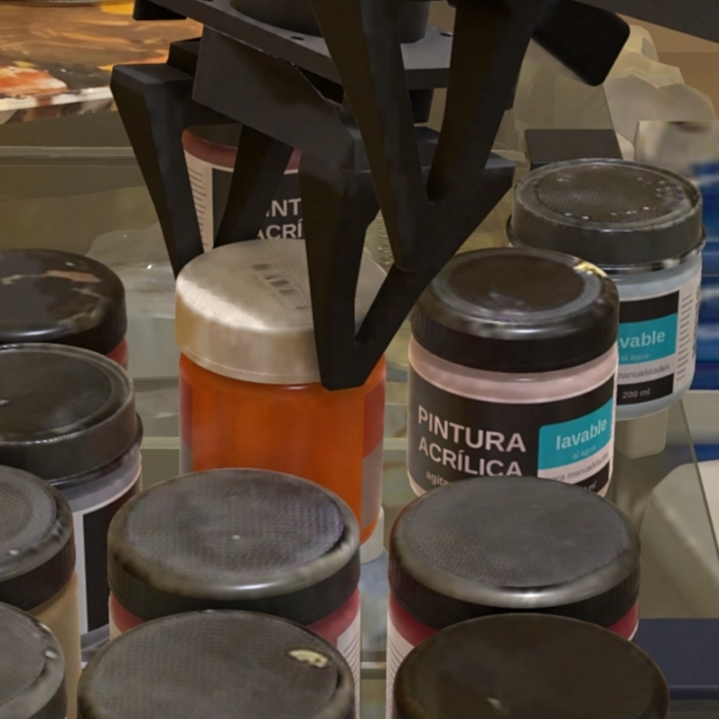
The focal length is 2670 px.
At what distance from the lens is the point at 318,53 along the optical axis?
2.356 feet

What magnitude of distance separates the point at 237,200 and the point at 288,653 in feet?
0.627

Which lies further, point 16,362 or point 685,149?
point 685,149

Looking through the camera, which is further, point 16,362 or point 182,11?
point 16,362

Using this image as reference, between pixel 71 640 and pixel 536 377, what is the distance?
0.619 ft

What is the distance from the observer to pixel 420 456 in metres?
0.879

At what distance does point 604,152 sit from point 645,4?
2.215ft

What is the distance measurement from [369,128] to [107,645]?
177 mm

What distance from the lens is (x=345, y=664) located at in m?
0.667

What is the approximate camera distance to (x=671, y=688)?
786mm

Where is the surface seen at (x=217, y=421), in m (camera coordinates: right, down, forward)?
(-0.042, 0.018, 0.782)

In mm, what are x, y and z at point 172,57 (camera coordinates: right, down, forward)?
(-56, -90, 796)

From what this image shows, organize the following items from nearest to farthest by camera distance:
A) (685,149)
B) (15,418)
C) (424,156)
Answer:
1. (424,156)
2. (15,418)
3. (685,149)

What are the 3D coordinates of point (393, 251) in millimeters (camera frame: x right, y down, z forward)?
(7, -23, 576)

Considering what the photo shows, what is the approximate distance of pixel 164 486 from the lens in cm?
74.6

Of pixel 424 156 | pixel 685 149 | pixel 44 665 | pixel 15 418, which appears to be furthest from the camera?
pixel 685 149

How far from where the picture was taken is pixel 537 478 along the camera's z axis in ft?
2.468

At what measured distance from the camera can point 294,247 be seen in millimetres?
811

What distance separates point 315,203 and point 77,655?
14.2 centimetres

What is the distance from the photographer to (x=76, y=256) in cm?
88.7

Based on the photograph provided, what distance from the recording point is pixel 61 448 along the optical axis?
0.773 metres

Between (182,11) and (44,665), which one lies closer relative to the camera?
(44,665)
